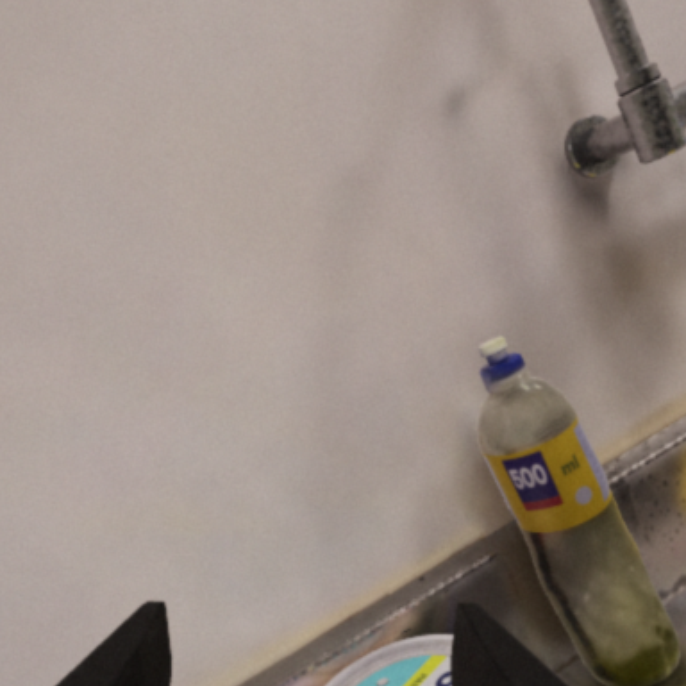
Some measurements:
The dish soap bottle at (x=570, y=522) sits 41.1 centimeters from the camera.
The estimated depth of the grey metallic tap at (x=642, y=125) from the camera is 43.3 centimeters.
Pixel (x=647, y=493) lies at roughly 49.7 centimeters from the camera.
